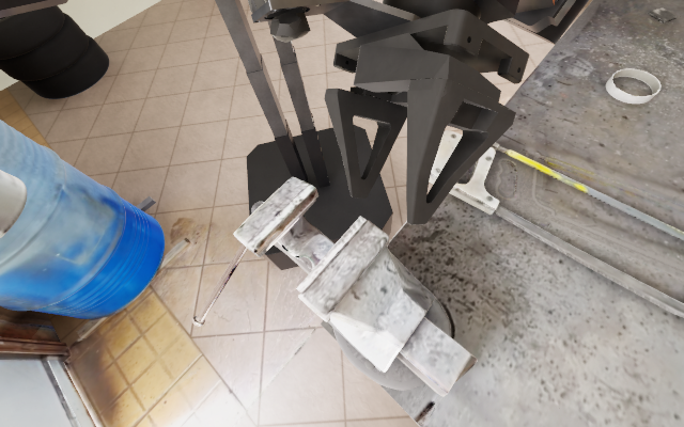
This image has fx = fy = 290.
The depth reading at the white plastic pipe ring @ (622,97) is 0.51 m.
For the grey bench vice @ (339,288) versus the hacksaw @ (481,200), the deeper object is the hacksaw.
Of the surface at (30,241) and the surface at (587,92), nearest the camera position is the surface at (587,92).
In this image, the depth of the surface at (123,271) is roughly 1.26 m.
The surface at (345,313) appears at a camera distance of 0.28 m.
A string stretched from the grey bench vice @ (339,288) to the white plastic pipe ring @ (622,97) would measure 0.62 m.
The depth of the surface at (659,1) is 0.64 m.
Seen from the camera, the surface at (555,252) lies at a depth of 0.41 m.
